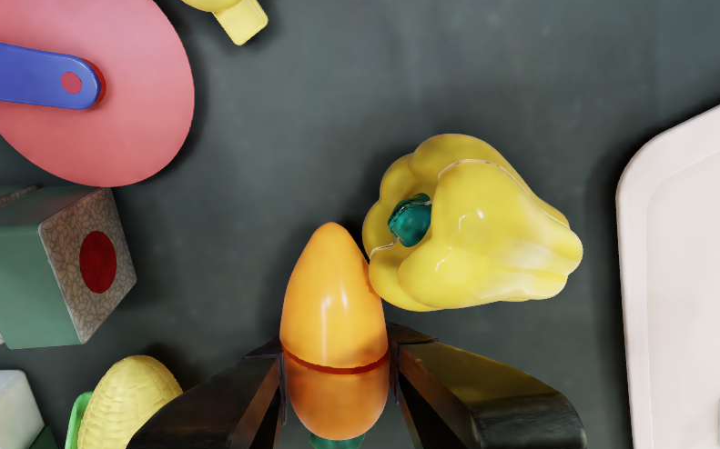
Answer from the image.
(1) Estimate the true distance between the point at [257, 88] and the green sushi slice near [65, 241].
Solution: Approx. 68 mm
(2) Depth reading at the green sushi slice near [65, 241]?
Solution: Approx. 100 mm
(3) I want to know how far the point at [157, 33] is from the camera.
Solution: Approx. 105 mm
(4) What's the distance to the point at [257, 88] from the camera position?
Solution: Approx. 120 mm
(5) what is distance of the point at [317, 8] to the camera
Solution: Approx. 114 mm
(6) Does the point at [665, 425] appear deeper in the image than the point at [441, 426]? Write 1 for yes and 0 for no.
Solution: 1
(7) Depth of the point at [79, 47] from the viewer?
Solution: Approx. 103 mm
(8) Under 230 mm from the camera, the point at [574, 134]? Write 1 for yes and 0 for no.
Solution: 1
